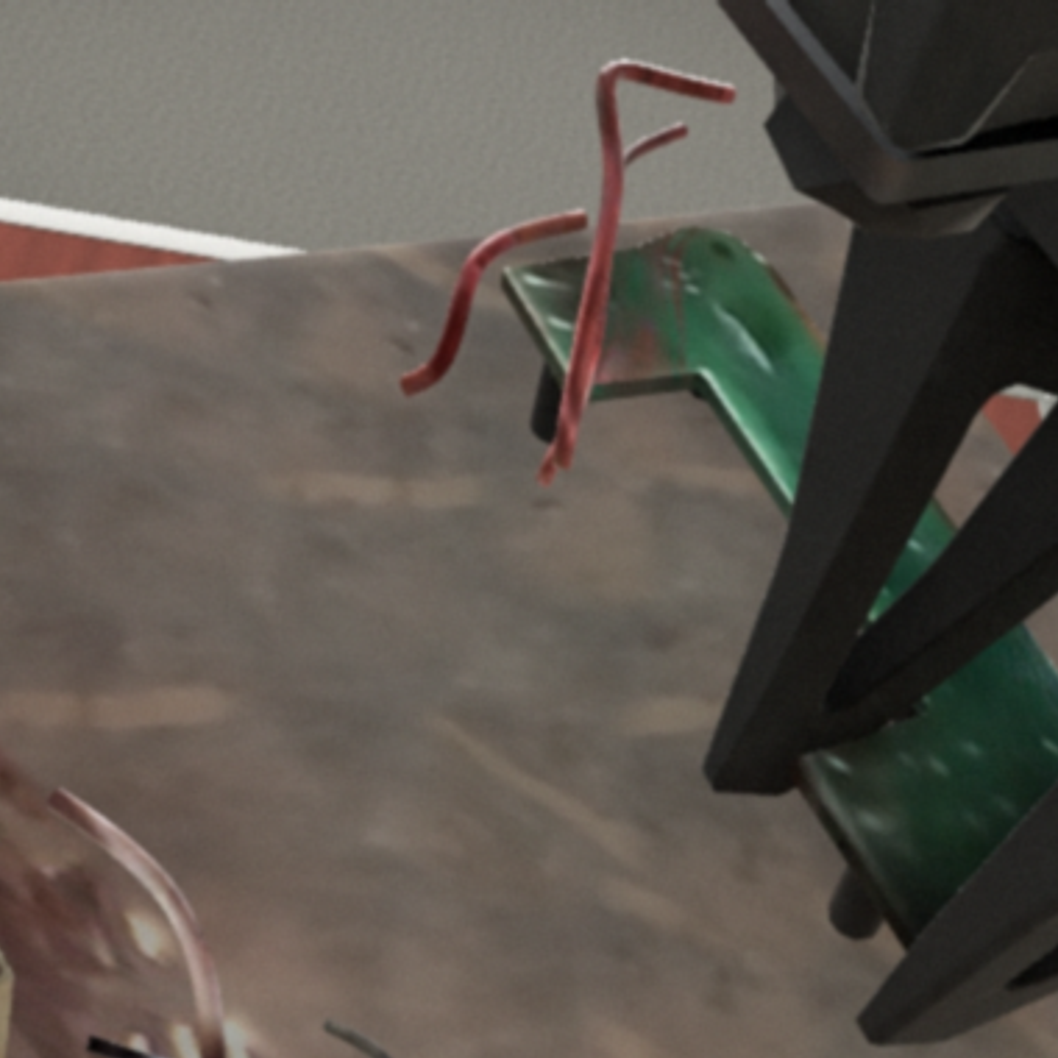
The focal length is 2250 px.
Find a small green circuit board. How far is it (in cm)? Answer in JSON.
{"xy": [758, 346], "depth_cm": 29.9}
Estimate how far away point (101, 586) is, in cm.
30.6
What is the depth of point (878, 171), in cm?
13.4
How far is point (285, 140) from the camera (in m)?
1.827
